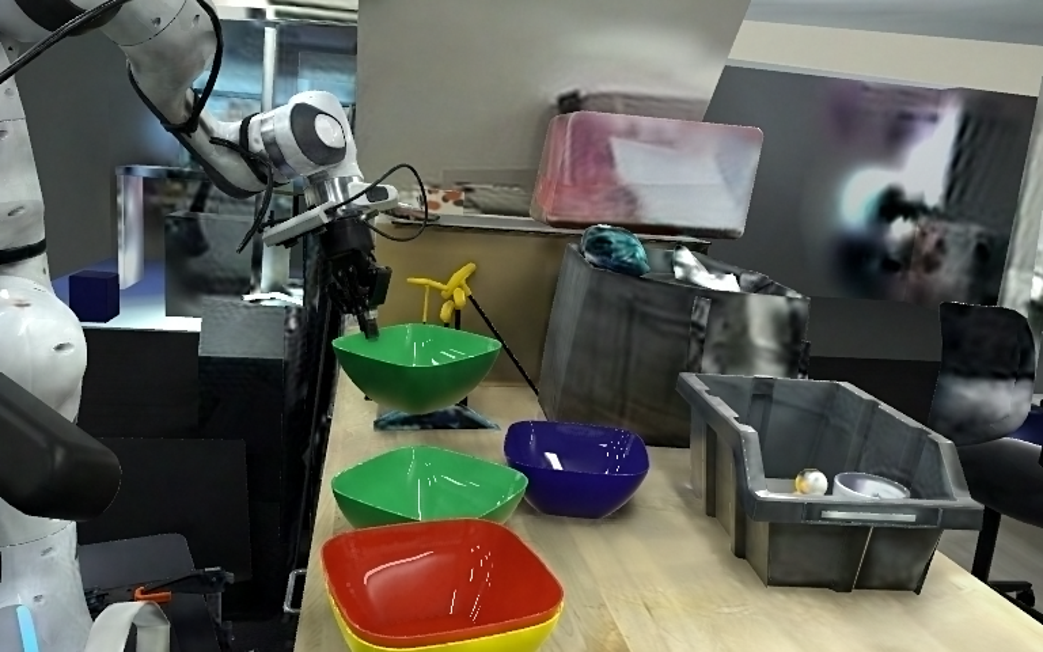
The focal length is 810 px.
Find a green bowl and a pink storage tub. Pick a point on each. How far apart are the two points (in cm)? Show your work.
Green bowl: pixel (402, 368), depth ~ 101.2 cm
Pink storage tub: pixel (712, 182), depth ~ 173.9 cm
Gap in the image plane ~ 66.6 cm
Depth gap = 173.9 - 101.2 = 72.7 cm
Distance = sqrt(gap in the image plane**2 + depth gap**2) = sqrt(66.6**2 + 72.7**2) = 98.6 cm
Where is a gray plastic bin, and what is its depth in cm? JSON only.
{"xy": [787, 546], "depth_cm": 91.9}
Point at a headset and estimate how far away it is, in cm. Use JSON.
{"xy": [107, 636], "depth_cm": 68.3}
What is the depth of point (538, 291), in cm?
165.1
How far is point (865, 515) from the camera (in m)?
0.888
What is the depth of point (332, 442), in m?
1.288
